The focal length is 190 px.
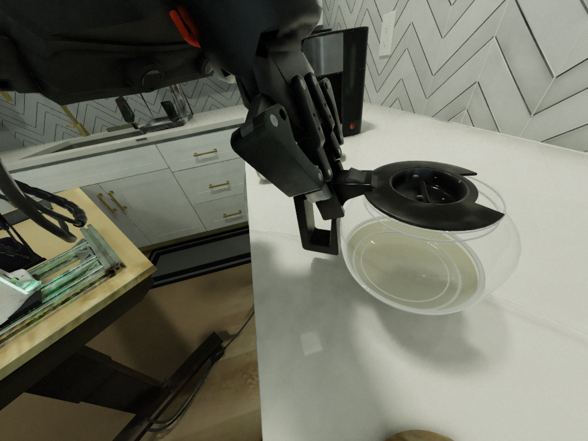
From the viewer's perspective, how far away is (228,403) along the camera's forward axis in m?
0.844

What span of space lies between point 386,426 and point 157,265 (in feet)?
6.167

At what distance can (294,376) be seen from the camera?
16.2 centimetres

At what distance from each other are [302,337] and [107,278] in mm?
668

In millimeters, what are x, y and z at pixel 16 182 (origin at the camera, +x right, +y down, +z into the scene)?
(-287, -39, 194)

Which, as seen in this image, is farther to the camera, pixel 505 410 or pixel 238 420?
pixel 238 420

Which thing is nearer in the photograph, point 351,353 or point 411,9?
point 351,353

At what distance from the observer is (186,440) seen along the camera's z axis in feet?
2.540

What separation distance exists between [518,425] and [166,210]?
5.712 ft

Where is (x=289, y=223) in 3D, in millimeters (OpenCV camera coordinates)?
(-7, 4, 320)

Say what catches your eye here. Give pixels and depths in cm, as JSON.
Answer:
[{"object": "glass coffee pot", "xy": [412, 219], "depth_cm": 11.7}]

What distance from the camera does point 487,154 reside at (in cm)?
40.3

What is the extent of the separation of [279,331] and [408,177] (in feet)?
0.625

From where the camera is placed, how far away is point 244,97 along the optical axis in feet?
0.345

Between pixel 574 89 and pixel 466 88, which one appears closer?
pixel 574 89

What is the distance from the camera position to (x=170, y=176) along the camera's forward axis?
50.77 inches

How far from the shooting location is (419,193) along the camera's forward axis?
14.8 cm

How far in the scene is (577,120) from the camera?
351 mm
